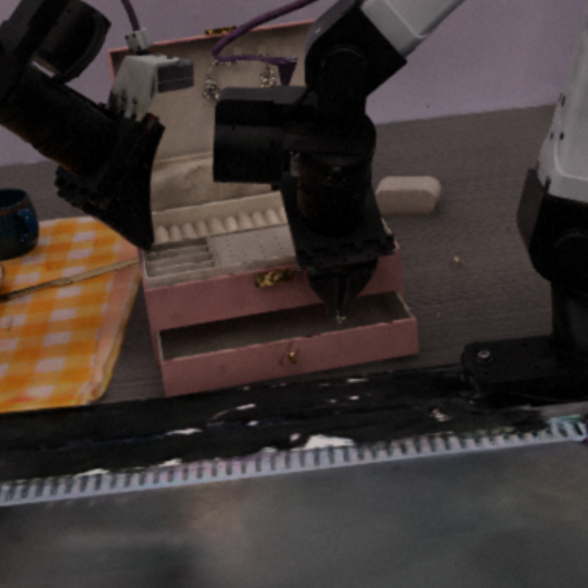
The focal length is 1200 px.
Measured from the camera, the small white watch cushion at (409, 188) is 52 in away.
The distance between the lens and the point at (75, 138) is 39 in.
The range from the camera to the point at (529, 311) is 43 in.
